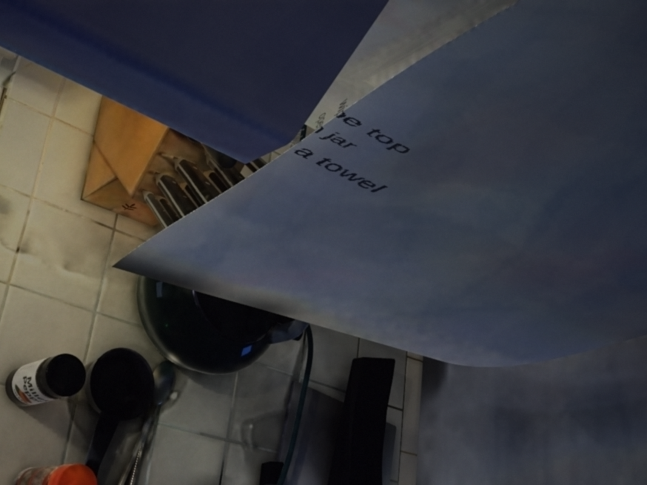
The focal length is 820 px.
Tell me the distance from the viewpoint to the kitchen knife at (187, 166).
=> Approximately 88.1 cm
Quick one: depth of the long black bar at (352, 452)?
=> Approximately 115.6 cm
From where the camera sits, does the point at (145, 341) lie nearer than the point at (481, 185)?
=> Nope
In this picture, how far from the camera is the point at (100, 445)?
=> Approximately 93.3 cm
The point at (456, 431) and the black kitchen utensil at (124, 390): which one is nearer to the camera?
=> The black kitchen utensil at (124, 390)
